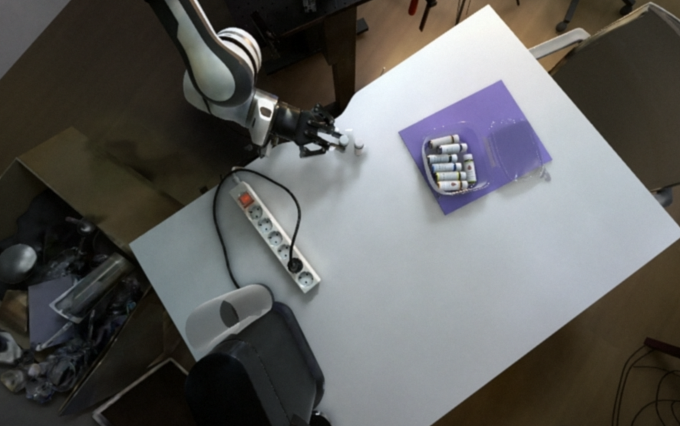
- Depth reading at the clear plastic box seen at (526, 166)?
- Approximately 75.3 centimeters
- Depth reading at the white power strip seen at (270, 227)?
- Approximately 76.4 centimeters
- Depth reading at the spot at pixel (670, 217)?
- Approximately 75.4 centimeters
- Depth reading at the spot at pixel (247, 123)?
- Approximately 62.0 centimeters
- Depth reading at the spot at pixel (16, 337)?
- Approximately 110.4 centimeters
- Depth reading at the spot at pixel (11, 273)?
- Approximately 105.7 centimeters
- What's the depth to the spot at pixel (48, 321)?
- Approximately 106.9 centimeters
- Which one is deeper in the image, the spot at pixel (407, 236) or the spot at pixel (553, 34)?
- The spot at pixel (553, 34)
